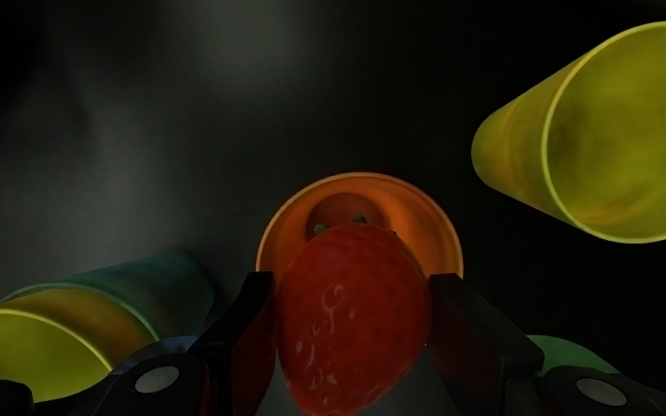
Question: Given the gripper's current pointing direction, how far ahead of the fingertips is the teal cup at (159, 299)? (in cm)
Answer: 5 cm or so.

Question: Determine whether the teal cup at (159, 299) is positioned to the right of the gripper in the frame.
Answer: No

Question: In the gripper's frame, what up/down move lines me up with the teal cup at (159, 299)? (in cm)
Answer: It's 2 cm down in the gripper's frame.

